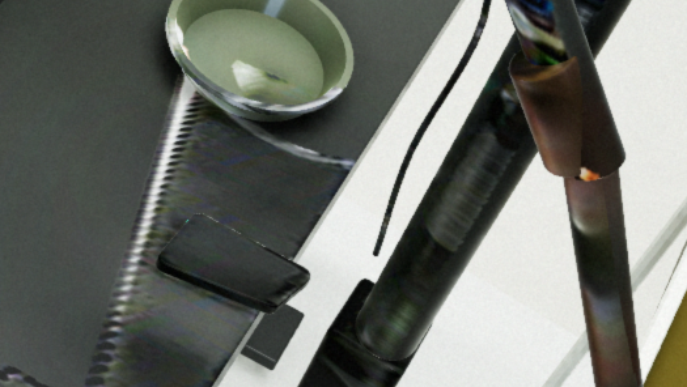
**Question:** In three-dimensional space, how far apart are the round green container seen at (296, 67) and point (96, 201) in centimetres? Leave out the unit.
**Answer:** 12.3

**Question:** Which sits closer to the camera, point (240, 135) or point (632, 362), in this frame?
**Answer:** point (632, 362)

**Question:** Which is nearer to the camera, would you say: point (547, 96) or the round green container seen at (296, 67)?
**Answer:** point (547, 96)

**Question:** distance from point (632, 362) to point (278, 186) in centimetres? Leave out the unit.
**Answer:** 18.6

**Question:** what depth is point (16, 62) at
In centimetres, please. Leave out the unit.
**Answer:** 60.7

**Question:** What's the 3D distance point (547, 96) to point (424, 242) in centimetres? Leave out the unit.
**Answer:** 11.3

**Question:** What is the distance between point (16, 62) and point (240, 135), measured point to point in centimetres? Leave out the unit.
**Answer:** 9.6

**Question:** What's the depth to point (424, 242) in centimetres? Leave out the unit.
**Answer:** 51.4

